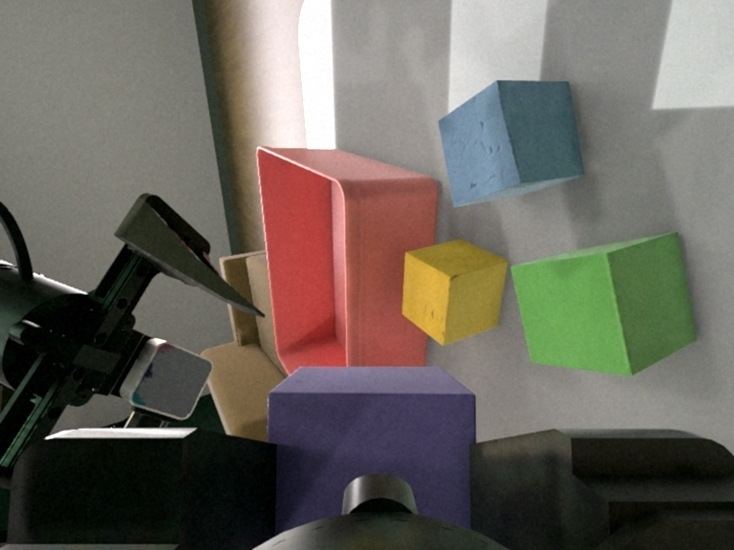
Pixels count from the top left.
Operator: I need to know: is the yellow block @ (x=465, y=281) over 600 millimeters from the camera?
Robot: Nope
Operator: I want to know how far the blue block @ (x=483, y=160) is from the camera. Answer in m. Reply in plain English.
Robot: From the lens, the blue block @ (x=483, y=160) is about 0.251 meters away.
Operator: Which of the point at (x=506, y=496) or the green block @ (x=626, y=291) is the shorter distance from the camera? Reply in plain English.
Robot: Between the point at (x=506, y=496) and the green block @ (x=626, y=291), the one more in the foreground is the point at (x=506, y=496).
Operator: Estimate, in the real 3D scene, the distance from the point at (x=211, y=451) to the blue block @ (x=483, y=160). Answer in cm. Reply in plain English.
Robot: The distance of the point at (x=211, y=451) from the blue block @ (x=483, y=160) is about 22.2 centimeters.
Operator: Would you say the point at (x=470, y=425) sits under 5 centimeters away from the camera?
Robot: Nope
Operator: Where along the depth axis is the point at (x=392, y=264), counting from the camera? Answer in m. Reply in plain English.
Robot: From where the picture was taken, the point at (x=392, y=264) is about 0.384 meters away.
